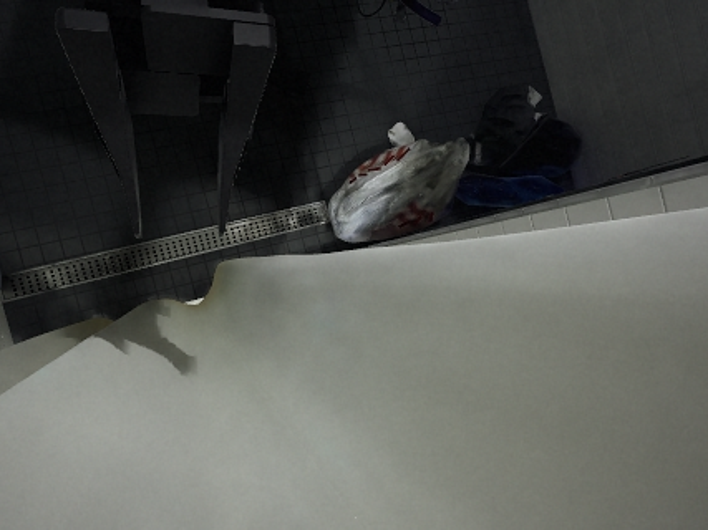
Query: Which lies at a shorter distance from the camera: the white plastic bag at (375, 199) or the black backpack at (554, 148)?
Result: Going with the white plastic bag.
Query: Does the spot at (541, 85) appear closer to the camera than the spot at (417, 378) in this picture?
Result: nope
Query: dist the black backpack at (554, 148) to the white plastic bag at (375, 199) (meters)?
Result: About 0.74 metres.
Query: Say the depth of the spot at (244, 133). [meters]
Result: It's roughly 0.29 metres from the lens.
Query: The spot at (151, 216) and the spot at (244, 133): distance (meters)?
Result: roughly 1.34 metres
Query: How much more depth does the spot at (158, 17) have than the spot at (378, 496) (meters)?
Result: Something like 0.03 metres.
Query: Estimate the camera's range to the spot at (151, 216). [meters]
Result: Approximately 1.52 metres.
Query: Tell me how far it is between the spot at (368, 103) and the spot at (158, 17). [meters]
Result: I'd say 1.57 metres.
